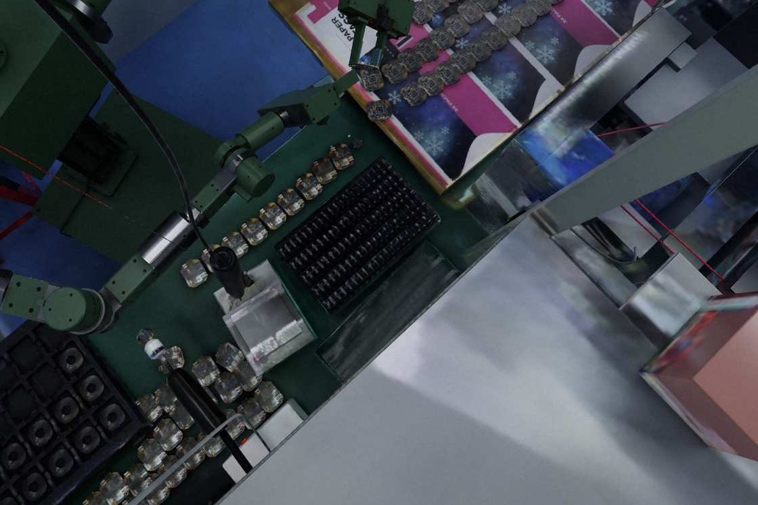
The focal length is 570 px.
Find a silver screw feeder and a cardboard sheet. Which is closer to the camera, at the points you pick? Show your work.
Silver screw feeder: pixel (264, 276), depth ≈ 116.7 cm
Cardboard sheet: pixel (532, 82), depth ≈ 131.0 cm
Compare the depths: 116.7 < 131.0
Answer: silver screw feeder
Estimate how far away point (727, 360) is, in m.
0.659
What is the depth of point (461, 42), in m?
1.332
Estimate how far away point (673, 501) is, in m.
0.740
